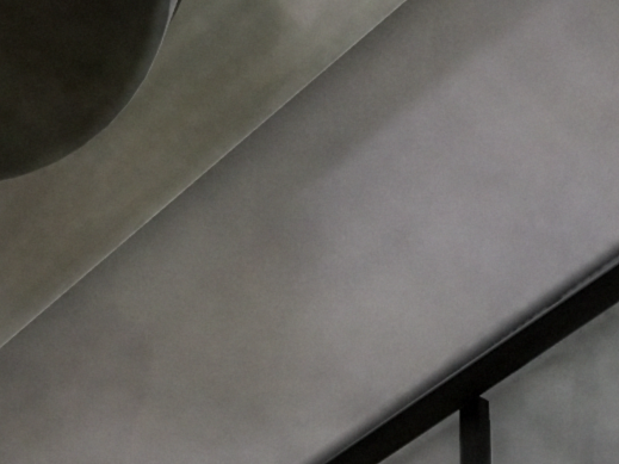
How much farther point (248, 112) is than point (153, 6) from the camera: 0.11 metres.
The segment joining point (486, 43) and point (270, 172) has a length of 0.05 metres.
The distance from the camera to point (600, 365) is 0.32 metres.
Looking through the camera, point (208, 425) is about 0.31 metres away.
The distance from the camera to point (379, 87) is 0.27 metres.
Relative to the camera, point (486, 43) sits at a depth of 0.26 metres.
